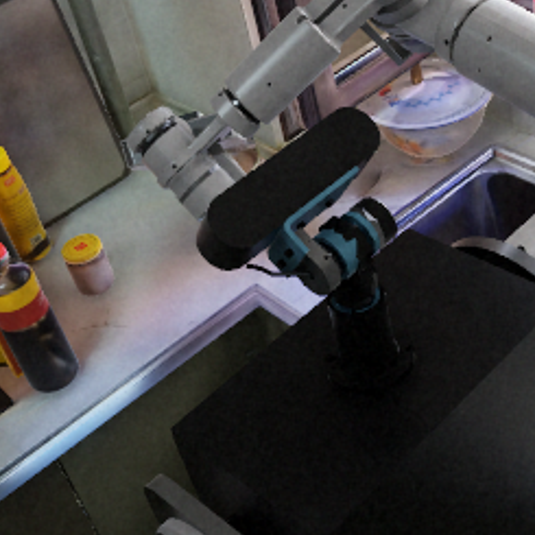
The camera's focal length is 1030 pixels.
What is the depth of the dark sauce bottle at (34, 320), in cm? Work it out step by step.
Actual size ≈ 8.0 cm
Endpoints: (3, 336), (54, 310)
Apparent size = √((54 − 3)² + (336 − 310)²) = 57 px
Distance = focal length × actual size ÷ apparent size = 1030 × 8.0 ÷ 57 = 144.6 cm
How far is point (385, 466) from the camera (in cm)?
72.5
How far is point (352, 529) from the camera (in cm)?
70.8
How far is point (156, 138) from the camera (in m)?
1.190
